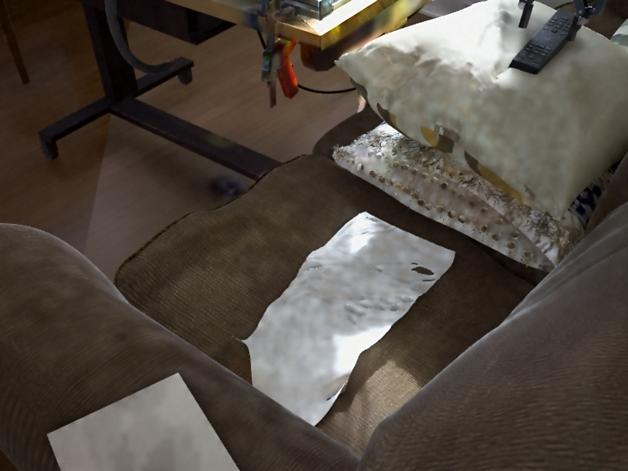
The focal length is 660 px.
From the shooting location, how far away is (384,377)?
0.921 metres

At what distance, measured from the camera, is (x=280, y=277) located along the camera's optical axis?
3.548 feet

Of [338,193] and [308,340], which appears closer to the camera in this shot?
[308,340]

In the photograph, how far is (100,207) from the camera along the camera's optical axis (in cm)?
198.5

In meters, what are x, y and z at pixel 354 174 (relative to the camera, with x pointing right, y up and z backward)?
(0.079, 0.118, -1.278)

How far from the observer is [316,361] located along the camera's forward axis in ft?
3.087

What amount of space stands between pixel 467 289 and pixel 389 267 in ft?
0.420

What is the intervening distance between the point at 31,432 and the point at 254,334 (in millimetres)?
409

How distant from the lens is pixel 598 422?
0.407 meters

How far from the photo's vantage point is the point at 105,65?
2.151 meters

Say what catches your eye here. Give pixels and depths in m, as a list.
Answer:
- dark grey remote control [554, 37]: 1.031 m
- white towel [339, 320]: 0.994 m

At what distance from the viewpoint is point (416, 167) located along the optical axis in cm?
114.7

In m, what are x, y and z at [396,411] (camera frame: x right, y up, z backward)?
(0.076, -0.161, -0.603)

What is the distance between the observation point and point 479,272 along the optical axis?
108.0 centimetres

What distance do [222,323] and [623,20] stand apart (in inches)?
58.43

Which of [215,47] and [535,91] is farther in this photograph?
[215,47]

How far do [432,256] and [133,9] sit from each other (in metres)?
1.015

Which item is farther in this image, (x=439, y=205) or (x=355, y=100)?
(x=355, y=100)
